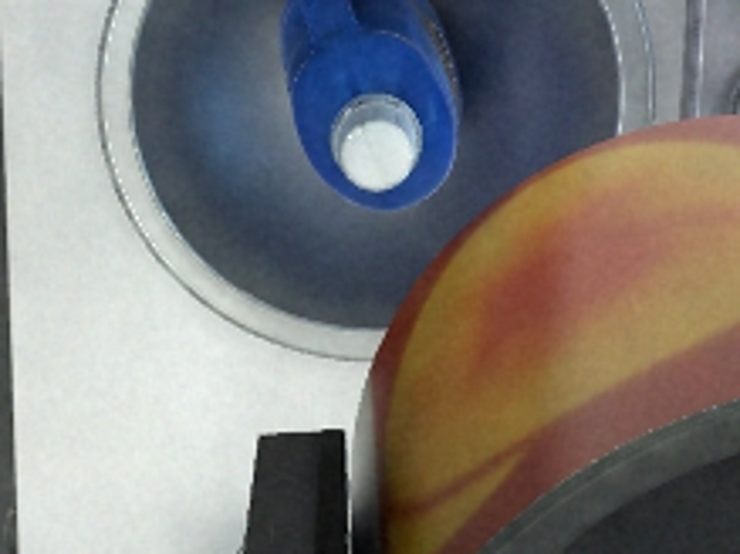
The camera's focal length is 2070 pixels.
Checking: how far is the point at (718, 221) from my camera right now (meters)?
Roughly 0.145 m from the viewpoint.
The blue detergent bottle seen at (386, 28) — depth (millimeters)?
Somewhere near 593 mm.
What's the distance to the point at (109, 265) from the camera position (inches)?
Looks like 24.9 in.
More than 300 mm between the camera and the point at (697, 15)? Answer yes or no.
yes
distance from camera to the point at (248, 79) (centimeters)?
Somewhere near 66.9 cm.
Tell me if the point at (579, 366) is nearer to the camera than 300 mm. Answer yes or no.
yes
